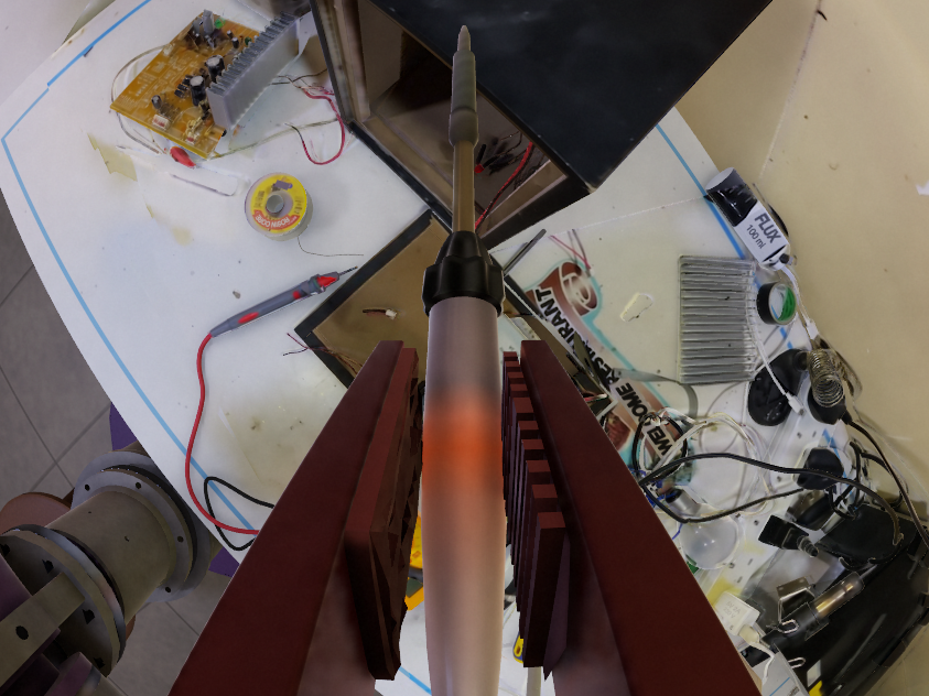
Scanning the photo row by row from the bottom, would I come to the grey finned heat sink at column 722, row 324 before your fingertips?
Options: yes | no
no
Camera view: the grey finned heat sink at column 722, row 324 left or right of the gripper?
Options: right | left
right
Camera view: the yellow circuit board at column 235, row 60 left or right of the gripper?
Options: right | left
left
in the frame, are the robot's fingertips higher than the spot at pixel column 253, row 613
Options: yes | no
yes
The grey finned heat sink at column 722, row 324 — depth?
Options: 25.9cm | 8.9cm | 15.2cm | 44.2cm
44.2cm
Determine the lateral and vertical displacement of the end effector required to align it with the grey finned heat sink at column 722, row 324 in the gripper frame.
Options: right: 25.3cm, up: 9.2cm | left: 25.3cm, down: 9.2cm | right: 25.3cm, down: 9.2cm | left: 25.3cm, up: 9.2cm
right: 25.3cm, down: 9.2cm
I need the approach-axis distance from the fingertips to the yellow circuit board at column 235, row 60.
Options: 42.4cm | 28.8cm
28.8cm
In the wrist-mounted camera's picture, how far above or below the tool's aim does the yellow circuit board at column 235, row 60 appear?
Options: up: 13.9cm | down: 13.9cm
up: 13.9cm
